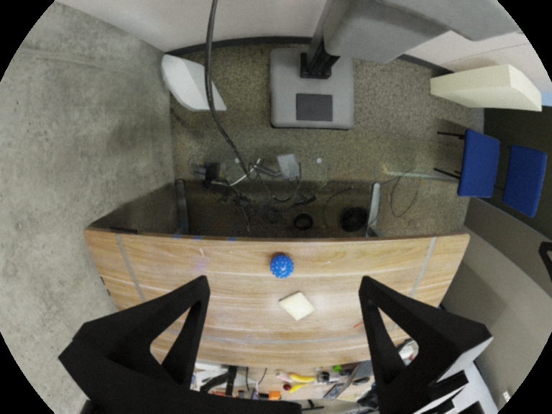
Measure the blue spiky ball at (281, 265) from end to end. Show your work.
Actual size: about 6.0 cm
Opposite edges: (281, 255), (281, 278)
Size in the image = 278 - 255 = 23 px
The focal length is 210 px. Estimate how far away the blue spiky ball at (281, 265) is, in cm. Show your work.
Distance = focal length * actual size / size in the image = 210 * 6.0 / 23 = 54.8 cm
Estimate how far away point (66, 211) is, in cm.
48.0
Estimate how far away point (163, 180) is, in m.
1.227
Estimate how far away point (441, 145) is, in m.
1.233
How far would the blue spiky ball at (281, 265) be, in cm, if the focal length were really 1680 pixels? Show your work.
Distance = focal length * actual size / size in the image = 1680 * 6.0 / 23 = 438.3 cm
